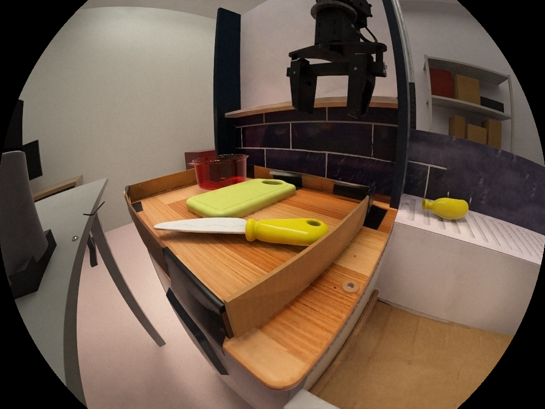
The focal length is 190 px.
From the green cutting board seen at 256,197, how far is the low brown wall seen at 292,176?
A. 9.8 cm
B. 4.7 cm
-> A.
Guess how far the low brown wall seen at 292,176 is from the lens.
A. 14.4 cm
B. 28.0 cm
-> B.
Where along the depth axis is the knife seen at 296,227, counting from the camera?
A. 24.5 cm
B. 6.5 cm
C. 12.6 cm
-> C.
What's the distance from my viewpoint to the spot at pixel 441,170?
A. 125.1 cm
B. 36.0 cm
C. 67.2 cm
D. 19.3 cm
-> D.
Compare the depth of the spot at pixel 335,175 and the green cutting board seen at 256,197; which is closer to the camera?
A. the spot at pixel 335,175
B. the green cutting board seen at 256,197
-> B.
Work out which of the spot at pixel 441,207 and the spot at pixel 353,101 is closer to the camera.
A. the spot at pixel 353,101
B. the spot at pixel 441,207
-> A.
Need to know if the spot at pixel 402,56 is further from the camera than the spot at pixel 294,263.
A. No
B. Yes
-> B.
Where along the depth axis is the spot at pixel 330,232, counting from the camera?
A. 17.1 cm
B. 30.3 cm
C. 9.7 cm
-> C.
